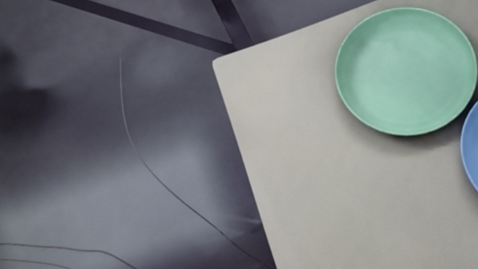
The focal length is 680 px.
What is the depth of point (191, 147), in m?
1.797
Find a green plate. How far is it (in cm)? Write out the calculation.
Position in the image: (374, 63)
Edge pixels: (335, 71), (477, 71)
Size in the image = 477 - 335 = 142 px
Real size ~ 19.1 cm
Depth = focal length * real size / size in the image = 680 * 19.1 / 142 = 91.5 cm
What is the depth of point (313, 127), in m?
0.936
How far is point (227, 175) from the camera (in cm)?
175.1
